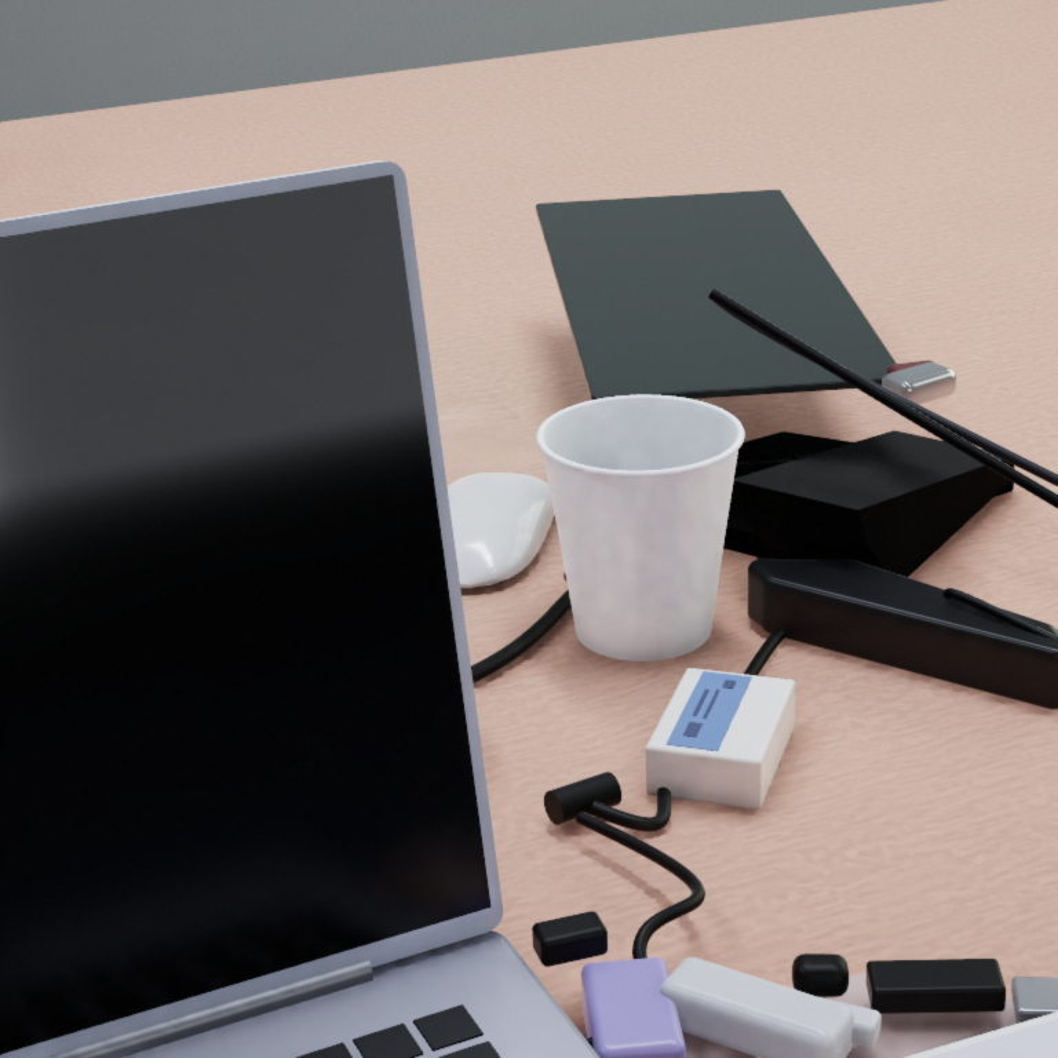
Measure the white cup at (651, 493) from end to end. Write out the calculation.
Physical span ≈ 11.0 cm
Opposite edges: (631, 395), (685, 654)
Span in pixels = √((685 - 631)² + (654 - 395)²) = 265 px
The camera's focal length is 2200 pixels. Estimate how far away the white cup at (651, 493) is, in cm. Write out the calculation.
Distance = focal length × physical span / span in pixels = 2200 × 11.0 / 265 = 91.3 cm
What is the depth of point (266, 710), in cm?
63.0
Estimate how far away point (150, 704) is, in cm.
61.5
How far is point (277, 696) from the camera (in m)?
0.631
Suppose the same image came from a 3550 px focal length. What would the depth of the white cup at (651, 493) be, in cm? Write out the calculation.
Distance = focal length × physical span / span in pixels = 3550 × 11.0 / 265 = 147.4 cm
